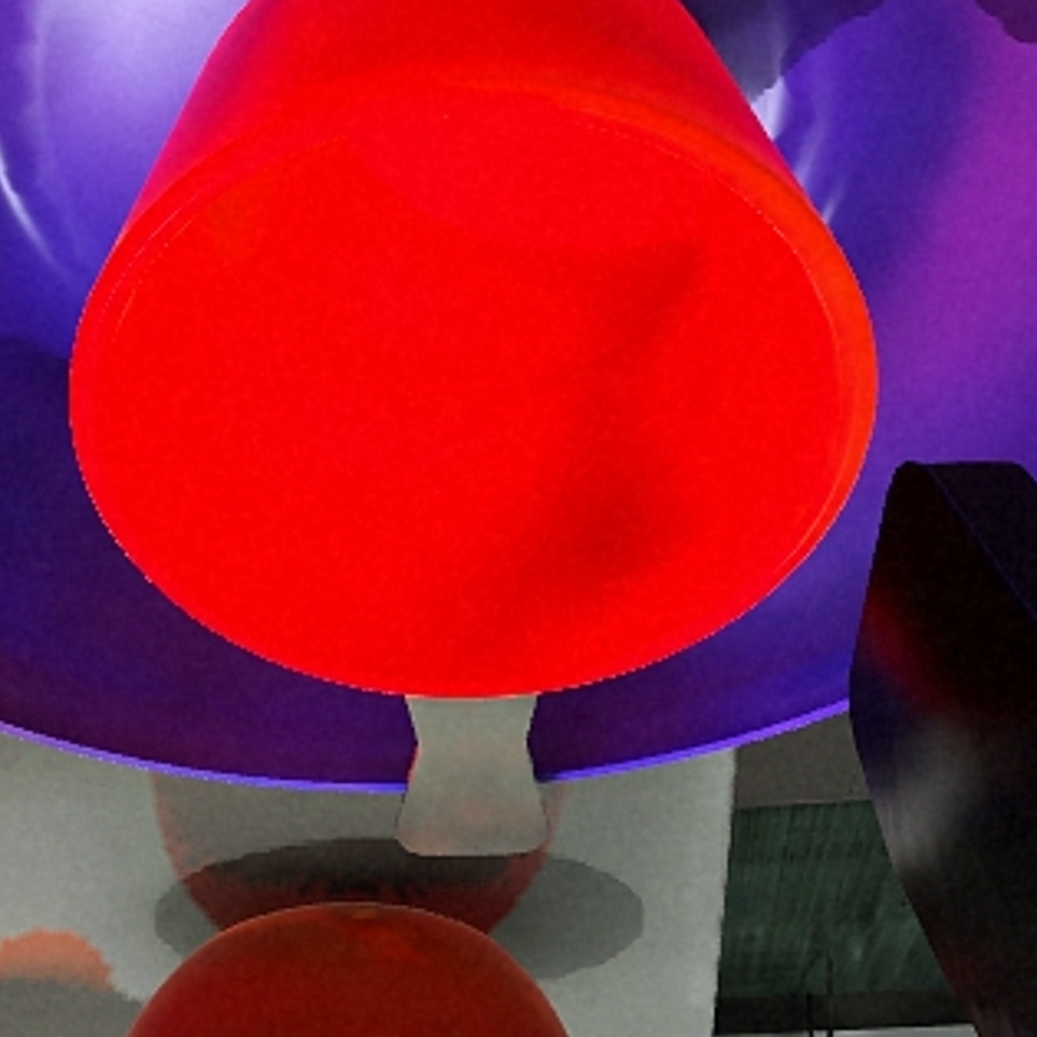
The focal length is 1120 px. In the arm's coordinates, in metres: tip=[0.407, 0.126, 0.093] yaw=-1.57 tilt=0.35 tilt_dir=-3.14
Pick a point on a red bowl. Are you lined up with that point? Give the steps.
Red bowl: pixel (423, 1015)
Where the gripper would land: (372, 169)
Error right in the picture ≈ 0.004 m
Error up in the picture ≈ -0.234 m
Picture right, in the arm's axes = (cos(yaw), sin(yaw)) = (cos(-1.57), sin(-1.57)) = (0.001, -1.000)
Picture up, in the arm's axes = (-sin(yaw), cos(yaw)) = (1.000, 0.001)
Move = error right × picture right + error up × picture up = 0.004 × (0.001, -1.000) + (-0.234) × (1.000, 0.001) = (-0.234, -0.004) m
Goal = tip + move = (0.407, 0.126) + (-0.234, -0.004) = (0.173, 0.122) m
Length of the move = √((-0.234)² + (-0.004)²) = 0.234 m
Lined up (within 0.02 m)? 0.234 ≥ 0.02, so no
